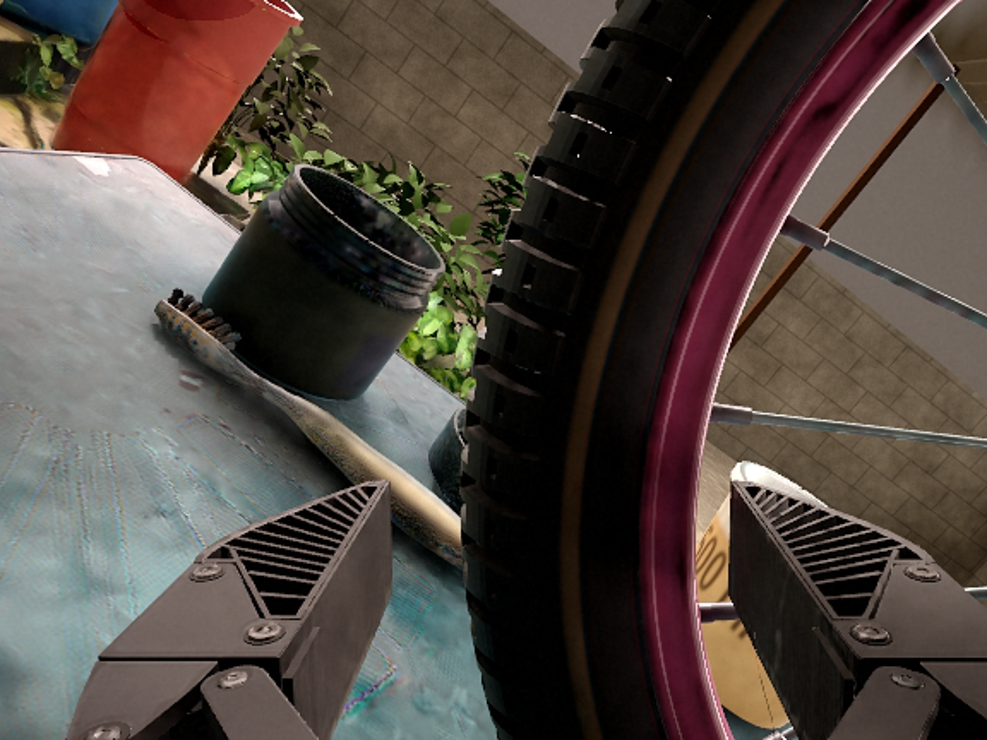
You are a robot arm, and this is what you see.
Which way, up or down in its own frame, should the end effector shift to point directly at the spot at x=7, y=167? up
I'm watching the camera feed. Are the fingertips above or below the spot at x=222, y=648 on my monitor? Above
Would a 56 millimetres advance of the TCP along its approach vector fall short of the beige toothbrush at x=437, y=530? Yes
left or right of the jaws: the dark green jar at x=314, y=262 left
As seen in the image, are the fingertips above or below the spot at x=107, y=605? Above
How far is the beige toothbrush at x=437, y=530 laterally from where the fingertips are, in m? 0.047 left
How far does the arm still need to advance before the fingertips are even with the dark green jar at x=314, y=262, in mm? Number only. 164
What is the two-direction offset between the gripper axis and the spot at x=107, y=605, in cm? 11.6 left and 3.0 down
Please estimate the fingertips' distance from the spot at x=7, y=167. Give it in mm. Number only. 319
